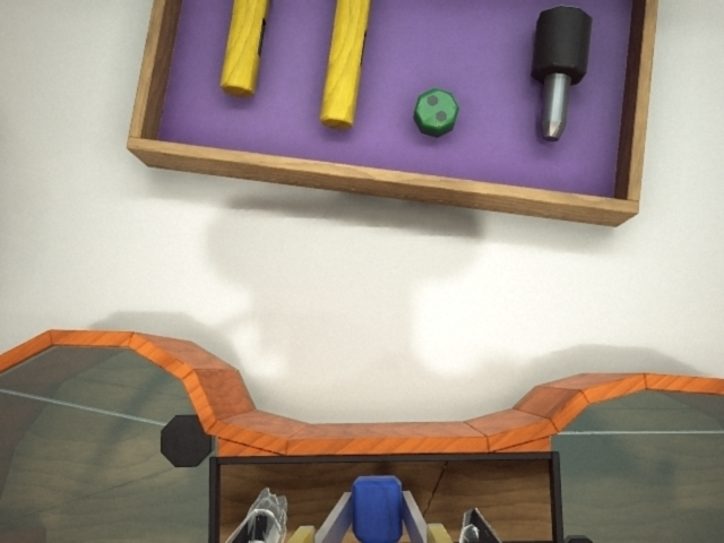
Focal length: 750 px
<question>Depth to the long yellow bar seen at [344, 37], please.
A) 4.7 in
B) 6.8 in
C) 9.8 in</question>
<answer>C</answer>
<question>What's the depth of pixel [526, 385] in this frame?
A) 13.7 in
B) 9.8 in</question>
<answer>B</answer>
<question>Taking 6 in as the threshold, is the small green cylinder seen at [437, 113] beyond it from the camera?
A) Yes
B) No</question>
<answer>A</answer>
